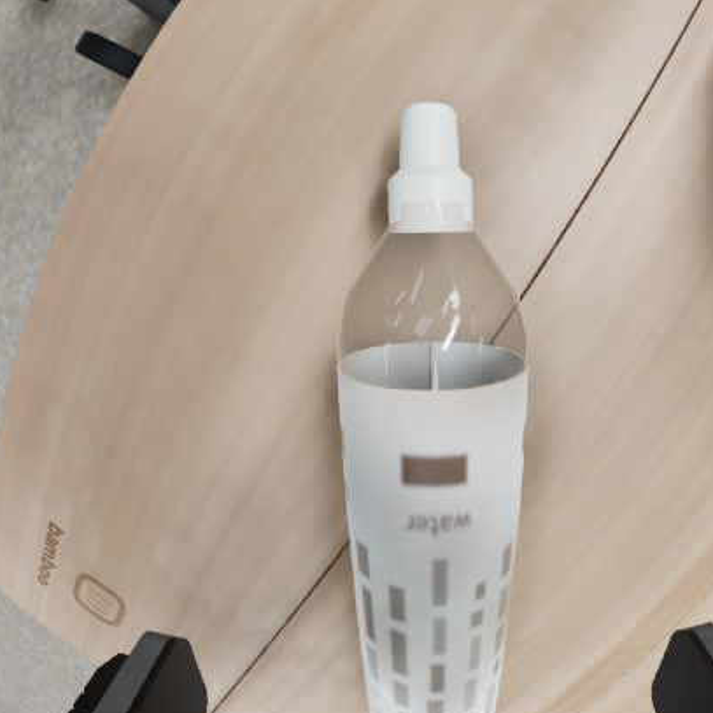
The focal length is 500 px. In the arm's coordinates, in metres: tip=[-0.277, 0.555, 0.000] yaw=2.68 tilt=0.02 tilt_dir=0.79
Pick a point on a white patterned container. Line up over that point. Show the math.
White patterned container: at (430, 463)
Going straight down, the gripper lands at: (428, 551)
Offset right in the image ≈ 0.000 m
Offset up in the image ≈ 0.025 m
Image right, in the arm's axes = (cos(yaw), sin(yaw)) = (cos(2.68), sin(2.68)) = (-0.895, 0.445)
Image up, in the arm's axes = (-sin(yaw), cos(yaw)) = (-0.445, -0.895)
Move = offset right * image right + offset up * image up = 0.000 * (-0.895, 0.445) + 0.025 * (-0.445, -0.895) = (-0.011, -0.022) m
New position = tip + move = (-0.277, 0.555) + (-0.011, -0.022) = (-0.288, 0.533) m
Length of the move = sqrt((-0.011)^2 + (-0.022)^2) = 0.025 m
Already lined up (within 0.02 m)? 0.025 >= 0.02, so no
